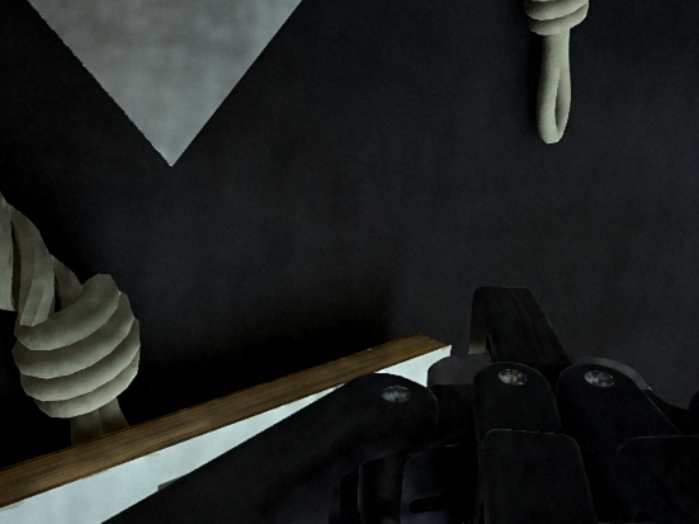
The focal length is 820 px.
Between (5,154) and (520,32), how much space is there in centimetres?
14.8

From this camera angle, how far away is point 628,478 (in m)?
0.102

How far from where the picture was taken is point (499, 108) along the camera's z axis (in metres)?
0.225

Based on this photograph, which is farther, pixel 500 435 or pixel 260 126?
pixel 260 126

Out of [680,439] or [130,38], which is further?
[130,38]

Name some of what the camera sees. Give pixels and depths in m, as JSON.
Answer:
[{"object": "beige rope", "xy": [67, 345], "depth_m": 0.123}]

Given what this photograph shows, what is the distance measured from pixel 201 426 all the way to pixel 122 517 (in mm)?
55

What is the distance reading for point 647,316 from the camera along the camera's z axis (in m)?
0.351

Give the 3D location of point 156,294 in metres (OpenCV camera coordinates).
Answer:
(-0.036, 0.006, 0.152)

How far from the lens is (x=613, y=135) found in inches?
11.15

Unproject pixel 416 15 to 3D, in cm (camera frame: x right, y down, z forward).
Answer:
(1.6, -5.7, 18.9)

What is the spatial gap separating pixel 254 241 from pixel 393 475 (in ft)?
0.215

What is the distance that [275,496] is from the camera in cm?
9.8

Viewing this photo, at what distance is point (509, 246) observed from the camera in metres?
0.247

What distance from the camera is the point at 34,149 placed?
0.417 ft

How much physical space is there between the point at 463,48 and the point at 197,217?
0.089 metres

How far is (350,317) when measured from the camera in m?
0.197

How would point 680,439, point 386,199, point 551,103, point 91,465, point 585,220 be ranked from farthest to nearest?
point 585,220
point 551,103
point 386,199
point 91,465
point 680,439
